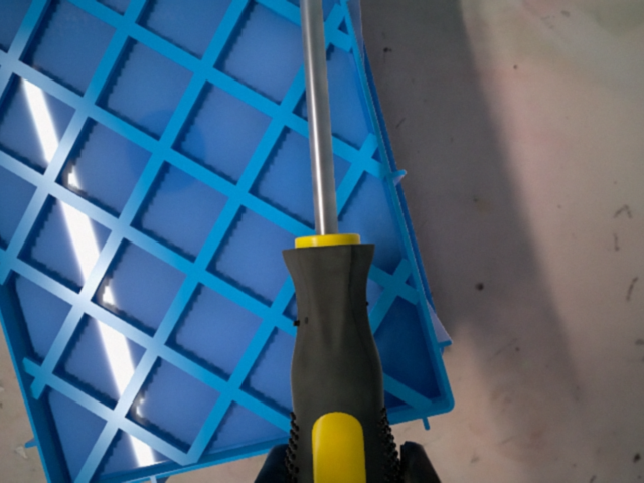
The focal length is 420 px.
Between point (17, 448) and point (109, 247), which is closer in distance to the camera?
point (109, 247)

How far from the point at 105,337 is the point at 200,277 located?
1.38 inches

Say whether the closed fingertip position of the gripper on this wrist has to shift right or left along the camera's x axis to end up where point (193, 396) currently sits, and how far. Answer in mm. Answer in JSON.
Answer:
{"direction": "left", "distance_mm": 42}

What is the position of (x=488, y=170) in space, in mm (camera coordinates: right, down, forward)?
(67, -28, 165)

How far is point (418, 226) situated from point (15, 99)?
0.459 feet

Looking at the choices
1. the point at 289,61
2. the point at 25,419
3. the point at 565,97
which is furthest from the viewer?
the point at 25,419

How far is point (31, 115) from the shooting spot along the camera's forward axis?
120 millimetres

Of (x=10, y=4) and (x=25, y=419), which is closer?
(x=10, y=4)

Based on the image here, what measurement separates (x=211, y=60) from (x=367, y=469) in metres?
0.104

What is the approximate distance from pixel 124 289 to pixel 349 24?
9.5 centimetres

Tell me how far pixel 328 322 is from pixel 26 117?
0.107 m

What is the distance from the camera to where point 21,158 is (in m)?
0.121

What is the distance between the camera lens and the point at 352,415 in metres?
0.079

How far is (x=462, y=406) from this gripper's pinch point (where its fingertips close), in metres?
0.097

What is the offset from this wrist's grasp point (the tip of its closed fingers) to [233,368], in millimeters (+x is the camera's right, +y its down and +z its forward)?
(-30, -13, 26)

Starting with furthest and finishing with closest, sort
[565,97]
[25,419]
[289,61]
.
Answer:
[25,419] > [565,97] > [289,61]

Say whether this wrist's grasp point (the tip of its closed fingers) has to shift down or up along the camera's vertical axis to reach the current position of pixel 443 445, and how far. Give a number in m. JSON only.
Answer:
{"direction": "down", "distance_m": 0.036}

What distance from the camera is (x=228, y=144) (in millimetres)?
116

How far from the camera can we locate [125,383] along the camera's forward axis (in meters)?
0.123

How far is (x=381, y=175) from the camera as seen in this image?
0.110 m

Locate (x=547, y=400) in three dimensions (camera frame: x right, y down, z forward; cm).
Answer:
(9.3, 6.6, 16.9)

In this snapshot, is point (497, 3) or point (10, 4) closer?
point (10, 4)

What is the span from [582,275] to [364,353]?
12.7 cm

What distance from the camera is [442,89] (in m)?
0.165

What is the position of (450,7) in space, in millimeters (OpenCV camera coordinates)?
(51, -92, 163)

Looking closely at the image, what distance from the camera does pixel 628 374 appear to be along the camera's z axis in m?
0.165

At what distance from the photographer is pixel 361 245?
0.084 m
